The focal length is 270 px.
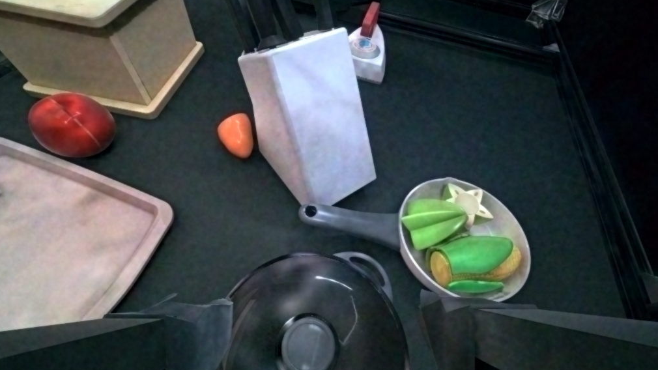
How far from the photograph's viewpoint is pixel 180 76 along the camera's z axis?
35.4 cm

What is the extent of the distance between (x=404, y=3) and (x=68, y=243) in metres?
0.652

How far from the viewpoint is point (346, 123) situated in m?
0.235

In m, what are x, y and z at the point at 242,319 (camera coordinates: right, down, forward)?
(-0.048, 0.075, 0.151)

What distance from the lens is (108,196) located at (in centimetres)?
25.9

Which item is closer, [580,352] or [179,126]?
[580,352]

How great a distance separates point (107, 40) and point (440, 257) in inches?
13.90

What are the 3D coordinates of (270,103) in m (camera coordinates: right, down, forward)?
(-0.046, -0.063, 0.217)

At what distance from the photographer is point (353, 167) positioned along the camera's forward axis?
9.98 inches

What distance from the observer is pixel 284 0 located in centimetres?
19.3

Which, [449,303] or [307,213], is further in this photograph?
[307,213]

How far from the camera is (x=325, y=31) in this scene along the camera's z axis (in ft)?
0.720

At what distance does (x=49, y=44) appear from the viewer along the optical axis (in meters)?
0.269

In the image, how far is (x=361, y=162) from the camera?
0.257 metres

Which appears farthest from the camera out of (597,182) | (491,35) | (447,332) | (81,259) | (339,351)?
(491,35)

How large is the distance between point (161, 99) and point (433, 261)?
0.344m

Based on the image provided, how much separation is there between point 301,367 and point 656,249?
1.181ft
